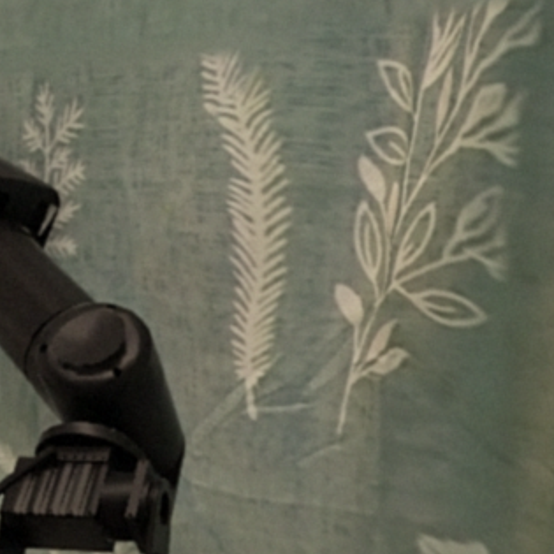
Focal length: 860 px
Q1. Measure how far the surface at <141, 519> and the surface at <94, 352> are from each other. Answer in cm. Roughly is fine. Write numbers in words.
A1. eleven centimetres

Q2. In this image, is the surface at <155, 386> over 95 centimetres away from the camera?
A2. no

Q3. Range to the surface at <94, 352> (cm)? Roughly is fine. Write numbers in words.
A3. fifty-two centimetres

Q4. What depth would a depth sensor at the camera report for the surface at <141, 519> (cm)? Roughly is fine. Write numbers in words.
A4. forty-seven centimetres

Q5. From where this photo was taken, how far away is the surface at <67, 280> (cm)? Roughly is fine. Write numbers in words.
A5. sixty-one centimetres

